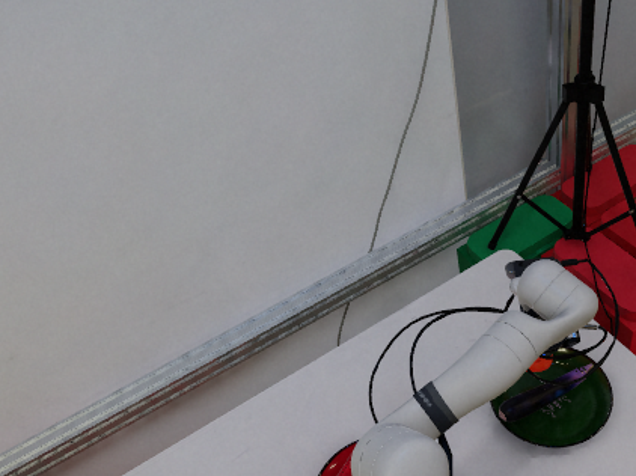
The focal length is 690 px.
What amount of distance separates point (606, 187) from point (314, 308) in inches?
32.42

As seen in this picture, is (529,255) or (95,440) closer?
(95,440)

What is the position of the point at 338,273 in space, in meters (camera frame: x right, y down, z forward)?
(0.051, 0.088, 1.732)

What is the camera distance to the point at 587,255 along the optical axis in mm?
1640

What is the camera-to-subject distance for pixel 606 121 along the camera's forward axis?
1.38m

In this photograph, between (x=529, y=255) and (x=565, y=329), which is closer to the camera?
(x=565, y=329)

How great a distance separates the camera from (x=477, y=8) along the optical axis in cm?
150.3

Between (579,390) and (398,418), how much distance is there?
61.2cm

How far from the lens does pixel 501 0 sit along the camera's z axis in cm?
152.0

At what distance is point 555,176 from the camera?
1.82 metres

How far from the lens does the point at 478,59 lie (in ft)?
5.21

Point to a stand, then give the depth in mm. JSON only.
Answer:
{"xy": [585, 91], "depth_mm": 1364}

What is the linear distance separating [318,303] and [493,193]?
0.55 metres

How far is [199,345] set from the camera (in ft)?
5.48

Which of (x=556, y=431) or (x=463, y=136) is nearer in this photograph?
(x=556, y=431)

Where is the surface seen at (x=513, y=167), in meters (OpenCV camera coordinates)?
(0.531, -0.190, 1.865)

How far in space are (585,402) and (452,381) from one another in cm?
56.5

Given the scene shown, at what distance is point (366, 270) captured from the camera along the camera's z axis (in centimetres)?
172.6
